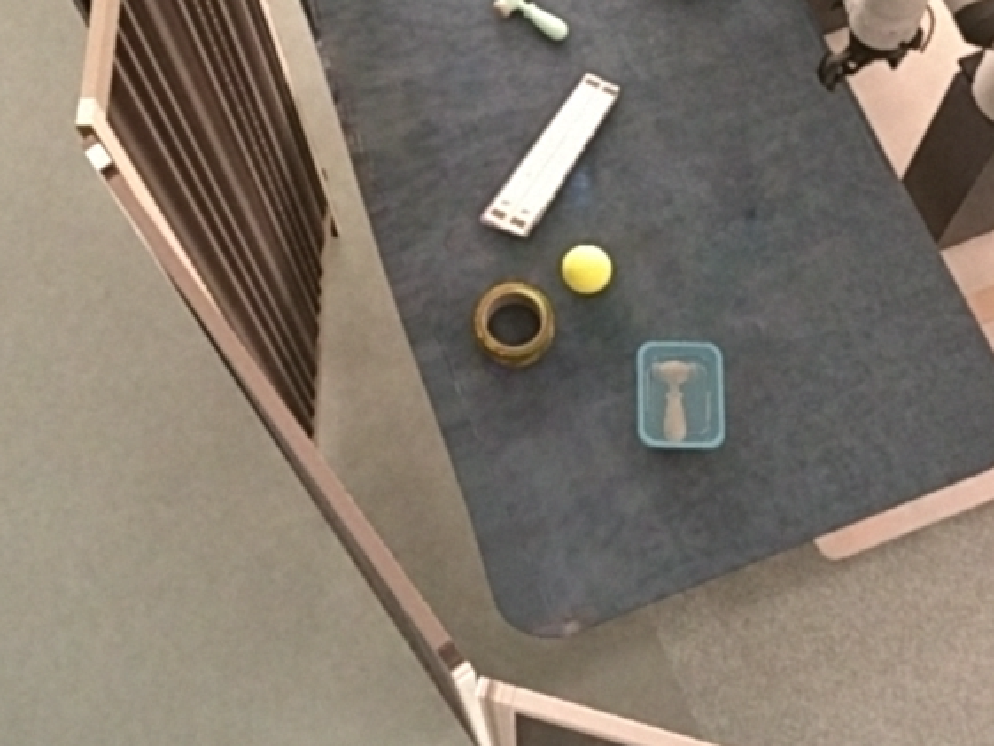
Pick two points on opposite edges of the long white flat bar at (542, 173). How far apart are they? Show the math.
Physical size: about 31.4 cm
Edges: (501, 229), (609, 83)
Size in the image = sqrt((609 - 501)^2 + (229 - 83)^2) = 182 px
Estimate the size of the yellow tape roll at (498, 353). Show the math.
Physical size: about 12.8 cm
Edges: (513, 283), (513, 366)
Size in the image = 366 - 283 = 83 px
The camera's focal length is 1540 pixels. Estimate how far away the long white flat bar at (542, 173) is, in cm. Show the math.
Depth = focal length * physical size / size in the image = 1540 * 31.4 / 182 = 265.7 cm
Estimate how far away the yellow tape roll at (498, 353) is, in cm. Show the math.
Depth = focal length * physical size / size in the image = 1540 * 12.8 / 83 = 237.5 cm
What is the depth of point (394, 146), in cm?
258.5
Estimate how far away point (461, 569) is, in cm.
304.5
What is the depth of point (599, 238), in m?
2.474
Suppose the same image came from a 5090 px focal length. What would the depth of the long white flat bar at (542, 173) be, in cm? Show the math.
Depth = focal length * physical size / size in the image = 5090 * 31.4 / 182 = 878.2 cm
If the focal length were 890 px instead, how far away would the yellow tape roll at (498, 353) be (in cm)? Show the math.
Depth = focal length * physical size / size in the image = 890 * 12.8 / 83 = 137.3 cm
